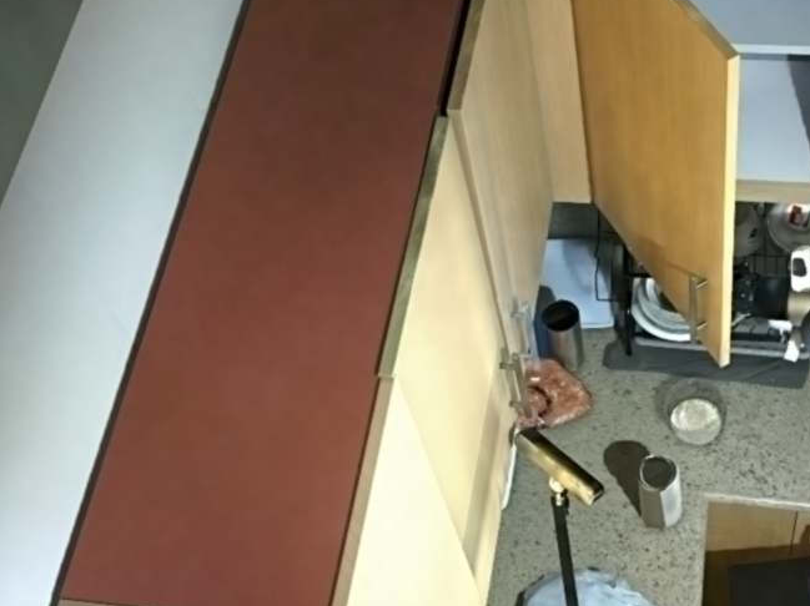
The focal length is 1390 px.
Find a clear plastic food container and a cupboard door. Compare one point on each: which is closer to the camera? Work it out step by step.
Clear plastic food container: at (682, 389), depth ≈ 290.6 cm
Cupboard door: at (654, 99), depth ≈ 198.3 cm
Depths: 198.3 < 290.6
Closer to the camera: cupboard door
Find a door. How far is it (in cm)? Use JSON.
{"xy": [448, 318], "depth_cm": 176.5}
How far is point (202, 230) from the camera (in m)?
1.661
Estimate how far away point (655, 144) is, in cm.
207.4
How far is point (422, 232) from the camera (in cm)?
161.1
